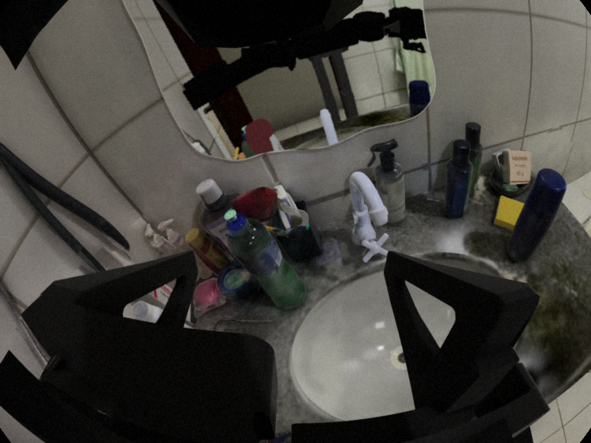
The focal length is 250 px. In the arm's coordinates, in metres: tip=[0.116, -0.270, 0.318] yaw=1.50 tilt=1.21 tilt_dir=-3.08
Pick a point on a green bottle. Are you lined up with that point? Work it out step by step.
Green bottle: pixel (262, 246)
Where the gripper would land, going straight down: (365, 372)
Offset right in the image ≈ -0.083 m
Offset up in the image ≈ 0.120 m
Image right, in the arm's axes = (cos(yaw), sin(yaw)) = (cos(1.50), sin(1.50)) = (0.071, 0.997)
Image up, in the arm's axes = (-sin(yaw), cos(yaw)) = (-0.997, 0.071)
Move = offset right × image right + offset up × image up = -0.083 × (0.071, 0.997) + 0.120 × (-0.997, 0.071) = (-0.126, -0.074) m
Goal = tip + move = (0.116, -0.270) + (-0.126, -0.074) = (-0.010, -0.344) m
Length of the move = √((-0.126)² + (-0.074)²) = 0.146 m
Lined up (within 0.02 m)? 0.146 ≥ 0.02, so no
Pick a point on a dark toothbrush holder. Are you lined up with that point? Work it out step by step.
Dark toothbrush holder: pixel (307, 244)
Where the gripper would land, going straight down: (365, 372)
Offset right in the image ≈ -0.060 m
Offset up in the image ≈ 0.207 m
Image right, in the arm's axes = (cos(yaw), sin(yaw)) = (cos(1.50), sin(1.50)) = (0.071, 0.997)
Image up, in the arm's axes = (-sin(yaw), cos(yaw)) = (-0.997, 0.071)
Move = offset right × image right + offset up × image up = -0.060 × (0.071, 0.997) + 0.207 × (-0.997, 0.071) = (-0.211, -0.045) m
Goal = tip + move = (0.116, -0.270) + (-0.211, -0.045) = (-0.095, -0.315) m
Length of the move = √((-0.211)² + (-0.045)²) = 0.216 m
Lined up (within 0.02 m)? 0.216 ≥ 0.02, so no
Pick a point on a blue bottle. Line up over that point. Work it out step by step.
Blue bottle: pixel (457, 210)
Where the gripper would land, going straight down: (365, 372)
Offset right in the image ≈ 0.231 m
Offset up in the image ≈ 0.217 m
Image right, in the arm's axes = (cos(yaw), sin(yaw)) = (cos(1.50), sin(1.50)) = (0.071, 0.997)
Image up, in the arm's axes = (-sin(yaw), cos(yaw)) = (-0.997, 0.071)
Move = offset right × image right + offset up × image up = 0.231 × (0.071, 0.997) + 0.217 × (-0.997, 0.071) = (-0.200, 0.246) m
Goal = tip + move = (0.116, -0.270) + (-0.200, 0.246) = (-0.084, -0.024) m
Length of the move = √((-0.200)² + 0.246²) = 0.317 m
Lined up to begin with (within 0.02 m)? 0.317 ≥ 0.02, so no
